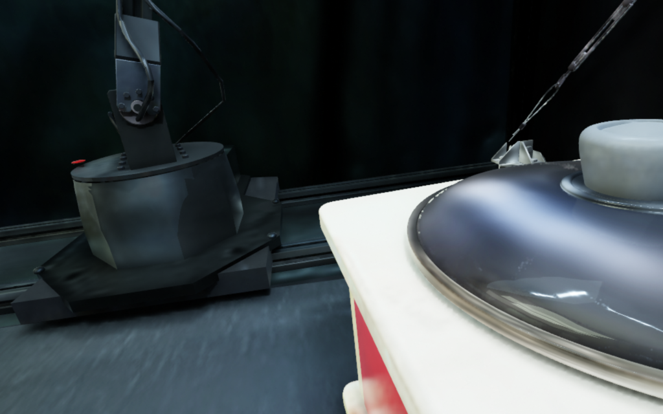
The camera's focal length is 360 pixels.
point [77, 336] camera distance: 265 mm
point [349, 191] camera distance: 490 mm
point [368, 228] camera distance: 124 mm
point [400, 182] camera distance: 488 mm
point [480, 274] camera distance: 77 mm
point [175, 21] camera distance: 466 mm
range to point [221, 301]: 287 mm
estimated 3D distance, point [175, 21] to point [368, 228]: 473 mm
